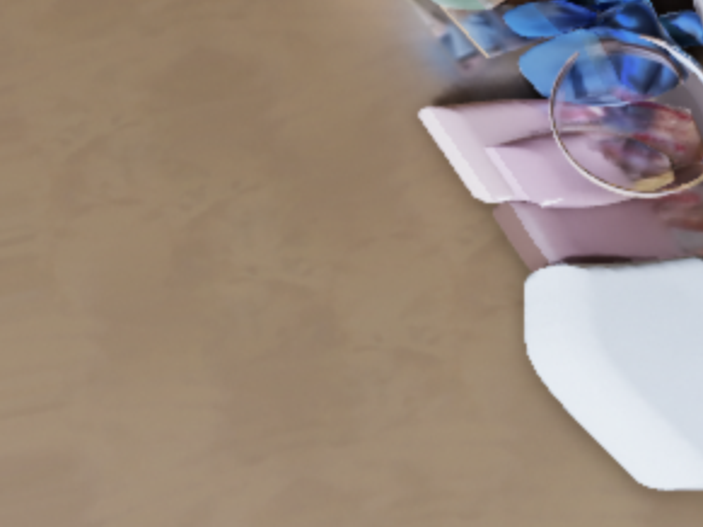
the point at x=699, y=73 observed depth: 92 cm
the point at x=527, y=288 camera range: 91 cm
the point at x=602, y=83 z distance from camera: 91 cm
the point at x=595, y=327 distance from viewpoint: 88 cm
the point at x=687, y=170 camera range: 90 cm
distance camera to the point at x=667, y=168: 90 cm
